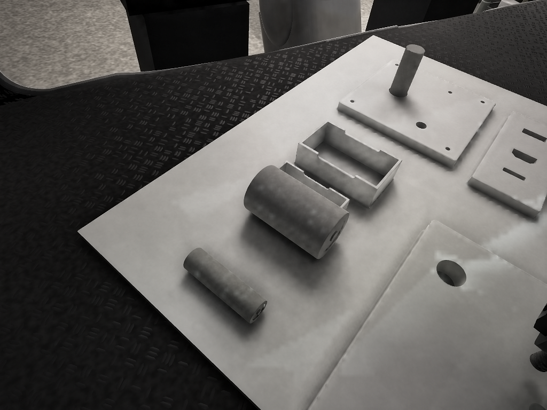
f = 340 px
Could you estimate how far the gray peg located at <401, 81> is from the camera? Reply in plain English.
It's 30.9 cm away.

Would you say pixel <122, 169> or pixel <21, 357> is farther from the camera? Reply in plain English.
That would be pixel <122, 169>.

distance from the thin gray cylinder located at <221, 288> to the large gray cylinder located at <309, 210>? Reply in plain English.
Best guess: 6.4 cm.

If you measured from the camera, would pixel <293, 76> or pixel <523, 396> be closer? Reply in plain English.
Pixel <523, 396> is closer.

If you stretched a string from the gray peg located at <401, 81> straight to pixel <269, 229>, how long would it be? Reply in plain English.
19.2 cm or so.

